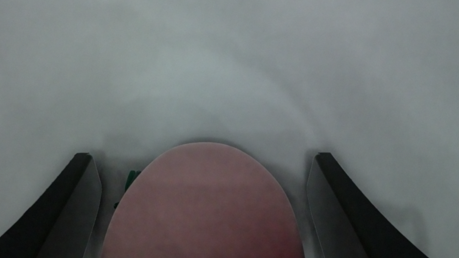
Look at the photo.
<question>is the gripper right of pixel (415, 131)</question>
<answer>no</answer>
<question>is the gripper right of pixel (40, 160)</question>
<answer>yes</answer>
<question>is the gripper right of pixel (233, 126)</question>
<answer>no</answer>
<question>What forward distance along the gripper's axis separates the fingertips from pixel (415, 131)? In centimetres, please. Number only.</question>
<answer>1.7</answer>
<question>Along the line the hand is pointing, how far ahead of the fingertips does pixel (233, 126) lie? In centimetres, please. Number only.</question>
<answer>1.9</answer>
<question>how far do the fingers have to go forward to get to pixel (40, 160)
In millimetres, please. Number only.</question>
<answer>8</answer>
